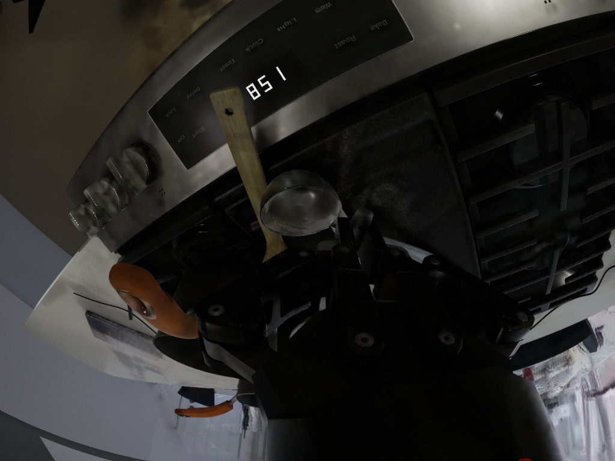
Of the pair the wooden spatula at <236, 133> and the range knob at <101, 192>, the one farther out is the range knob.
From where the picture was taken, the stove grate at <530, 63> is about 6.1 in away.
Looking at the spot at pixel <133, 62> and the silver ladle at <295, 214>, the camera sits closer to the silver ladle at <295, 214>.
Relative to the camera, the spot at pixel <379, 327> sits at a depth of 3.1 in.
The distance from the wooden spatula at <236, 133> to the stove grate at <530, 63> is 9.8 in.
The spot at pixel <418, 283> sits 4.0 in from the camera.
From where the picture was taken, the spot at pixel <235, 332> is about 3.2 in away.
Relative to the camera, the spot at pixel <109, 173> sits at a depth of 12.5 in.
